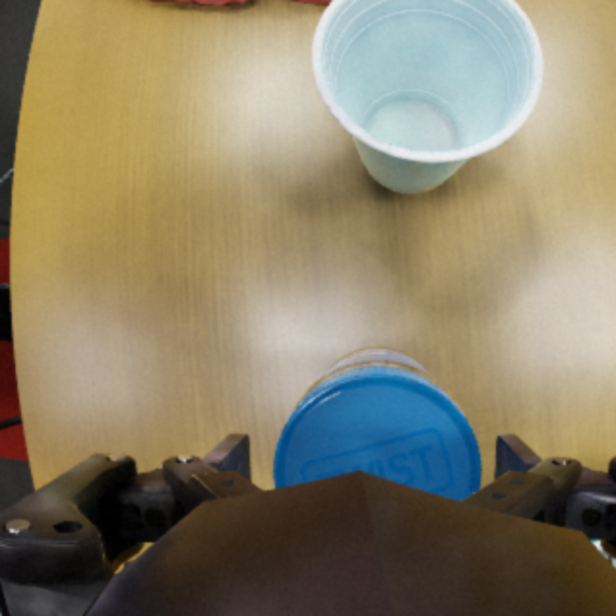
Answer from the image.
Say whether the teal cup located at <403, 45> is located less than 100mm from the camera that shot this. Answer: No
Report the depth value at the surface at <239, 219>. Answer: 301mm
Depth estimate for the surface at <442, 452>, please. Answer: 155mm
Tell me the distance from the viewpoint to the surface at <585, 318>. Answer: 268mm
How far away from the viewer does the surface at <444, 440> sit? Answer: 155mm
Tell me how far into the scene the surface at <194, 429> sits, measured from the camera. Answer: 303mm
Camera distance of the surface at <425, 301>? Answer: 284mm
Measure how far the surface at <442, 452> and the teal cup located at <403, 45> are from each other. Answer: 201mm
